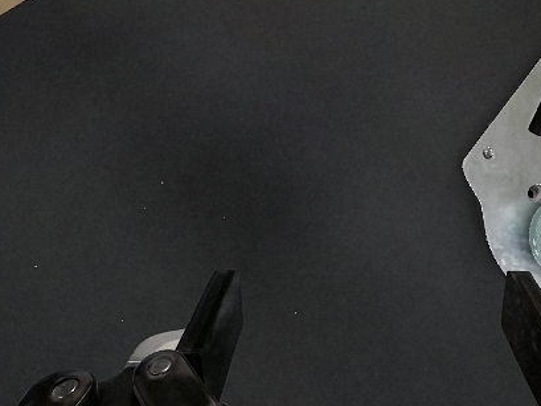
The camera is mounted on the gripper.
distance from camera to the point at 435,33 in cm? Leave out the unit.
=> 37.0
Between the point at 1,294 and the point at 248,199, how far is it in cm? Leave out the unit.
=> 21.2
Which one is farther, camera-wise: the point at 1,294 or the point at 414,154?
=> point at 1,294
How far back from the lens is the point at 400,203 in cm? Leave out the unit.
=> 37.3
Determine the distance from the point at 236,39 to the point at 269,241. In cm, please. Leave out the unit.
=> 17.3
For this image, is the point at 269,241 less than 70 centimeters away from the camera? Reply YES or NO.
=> YES
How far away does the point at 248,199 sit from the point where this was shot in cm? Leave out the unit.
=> 39.9
